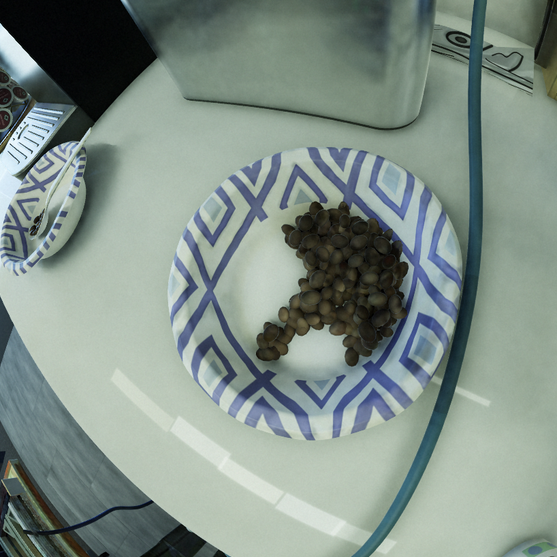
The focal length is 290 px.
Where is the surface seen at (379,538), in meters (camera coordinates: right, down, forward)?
(0.054, 0.136, 0.102)

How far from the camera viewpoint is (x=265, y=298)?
171 mm

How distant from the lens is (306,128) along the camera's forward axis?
20.1 cm

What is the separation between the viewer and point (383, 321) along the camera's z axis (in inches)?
5.55

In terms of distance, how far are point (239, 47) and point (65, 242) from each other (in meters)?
0.231

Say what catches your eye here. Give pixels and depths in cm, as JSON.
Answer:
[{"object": "blue cable", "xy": [474, 105], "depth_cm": 11.1}, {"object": "drip tray", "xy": [32, 141], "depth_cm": 24.4}]

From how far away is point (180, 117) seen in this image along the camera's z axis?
238 millimetres

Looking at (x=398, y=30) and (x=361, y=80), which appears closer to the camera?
(x=398, y=30)

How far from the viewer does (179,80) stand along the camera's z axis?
21.2 centimetres

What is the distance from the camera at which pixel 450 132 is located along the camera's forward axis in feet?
0.577

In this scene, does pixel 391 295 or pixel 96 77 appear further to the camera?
pixel 96 77

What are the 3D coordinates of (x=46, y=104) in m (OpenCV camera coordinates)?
(-0.349, -0.257, 0.277)

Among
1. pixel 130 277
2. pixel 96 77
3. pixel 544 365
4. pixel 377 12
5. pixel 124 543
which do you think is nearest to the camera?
pixel 377 12

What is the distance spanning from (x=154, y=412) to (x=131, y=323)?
66mm

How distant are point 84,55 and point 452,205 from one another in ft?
1.316

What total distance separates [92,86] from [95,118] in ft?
0.145

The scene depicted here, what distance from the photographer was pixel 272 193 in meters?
0.165

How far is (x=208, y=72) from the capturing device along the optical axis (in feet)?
0.624
